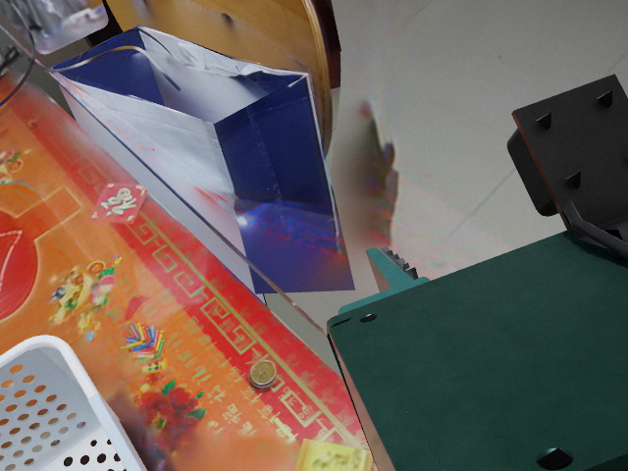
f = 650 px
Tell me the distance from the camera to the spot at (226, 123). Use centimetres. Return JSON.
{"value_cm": 68}
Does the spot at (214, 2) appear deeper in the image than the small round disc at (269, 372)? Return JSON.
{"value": true}
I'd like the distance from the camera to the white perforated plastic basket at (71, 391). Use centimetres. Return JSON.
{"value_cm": 47}
